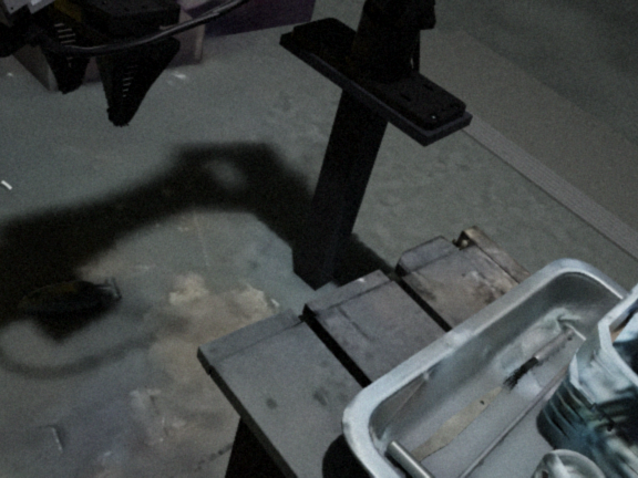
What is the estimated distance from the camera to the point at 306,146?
1.188 meters

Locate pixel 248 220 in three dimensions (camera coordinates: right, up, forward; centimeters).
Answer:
(-9.8, 2.6, 102.5)

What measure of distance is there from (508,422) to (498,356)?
2.01 inches

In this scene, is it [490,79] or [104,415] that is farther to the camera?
[490,79]

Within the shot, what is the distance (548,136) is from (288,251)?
0.653 metres

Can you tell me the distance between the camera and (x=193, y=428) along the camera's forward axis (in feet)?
2.519

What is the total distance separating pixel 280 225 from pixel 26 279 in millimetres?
340

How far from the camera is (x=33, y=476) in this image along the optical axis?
69.6 cm

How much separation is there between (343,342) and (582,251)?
769 millimetres

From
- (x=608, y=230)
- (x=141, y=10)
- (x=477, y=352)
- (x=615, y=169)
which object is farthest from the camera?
(x=615, y=169)

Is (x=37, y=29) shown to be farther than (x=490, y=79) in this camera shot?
No

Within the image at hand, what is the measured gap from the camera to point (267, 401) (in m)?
0.442

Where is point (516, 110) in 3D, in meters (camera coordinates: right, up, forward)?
(0.391, 0.255, 1.432)

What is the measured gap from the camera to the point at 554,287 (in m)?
0.523

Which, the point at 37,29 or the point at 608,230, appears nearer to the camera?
the point at 37,29

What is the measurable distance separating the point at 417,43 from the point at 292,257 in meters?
0.356

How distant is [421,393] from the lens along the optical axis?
43.7 cm

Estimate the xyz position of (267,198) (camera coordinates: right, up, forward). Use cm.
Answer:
(-7.5, 5.9, 107.0)

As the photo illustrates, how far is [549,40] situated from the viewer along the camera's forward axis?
1.740 m

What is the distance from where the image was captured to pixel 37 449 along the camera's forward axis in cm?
71.6

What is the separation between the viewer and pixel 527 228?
1158 mm

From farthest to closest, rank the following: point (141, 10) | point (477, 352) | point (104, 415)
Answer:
point (104, 415)
point (141, 10)
point (477, 352)

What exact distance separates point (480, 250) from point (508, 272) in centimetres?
3.0
